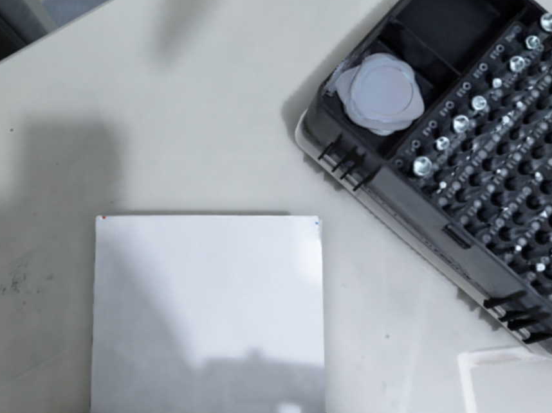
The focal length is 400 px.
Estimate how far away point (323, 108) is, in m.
0.154
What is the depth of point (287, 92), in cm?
19.7
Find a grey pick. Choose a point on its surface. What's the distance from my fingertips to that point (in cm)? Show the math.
Where the fingertips would meet: pixel (210, 407), depth ~ 17.5 cm
Grey pick: pixel (402, 99), depth ~ 16.1 cm
Ahead = object depth - fingertip depth = 16.1 - 17.5 = -1.4 cm
Right of the fingertips ~ 7.8 cm
Down from the fingertips ~ -13.0 cm
Distance = sqrt(ahead**2 + right**2 + down**2) = sqrt((-1.4)**2 + 7.8**2 + (-13.0)**2) = 15.2 cm
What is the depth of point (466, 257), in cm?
16.1
